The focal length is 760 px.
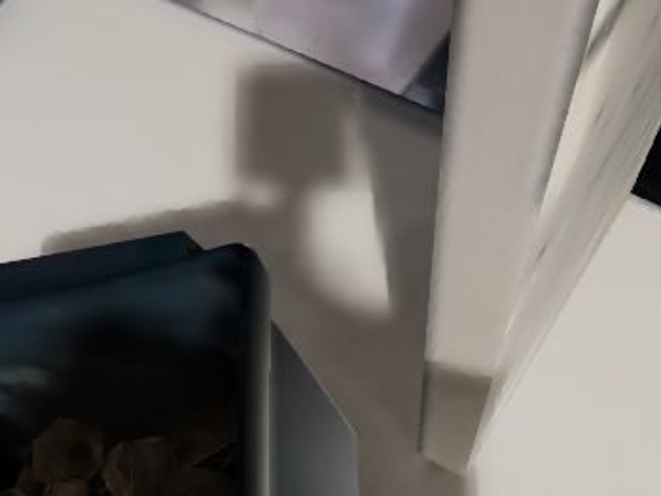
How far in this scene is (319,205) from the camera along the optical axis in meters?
0.278

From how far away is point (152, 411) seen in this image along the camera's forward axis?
0.168 m

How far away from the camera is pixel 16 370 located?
15.1 cm

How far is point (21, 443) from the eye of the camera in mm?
185

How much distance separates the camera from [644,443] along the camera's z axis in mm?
225

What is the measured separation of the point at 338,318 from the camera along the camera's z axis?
25.3 cm

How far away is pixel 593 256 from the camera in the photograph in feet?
0.857

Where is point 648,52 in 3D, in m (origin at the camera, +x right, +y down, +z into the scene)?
(0.053, -0.032, 0.136)

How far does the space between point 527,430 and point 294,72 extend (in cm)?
16.6

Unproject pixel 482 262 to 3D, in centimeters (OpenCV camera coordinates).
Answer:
(2.5, 0.3, 12.9)

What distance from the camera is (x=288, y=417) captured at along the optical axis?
13.4 cm

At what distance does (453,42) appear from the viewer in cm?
9.6

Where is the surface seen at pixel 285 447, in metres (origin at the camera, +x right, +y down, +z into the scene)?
(-0.008, 0.035, 0.129)
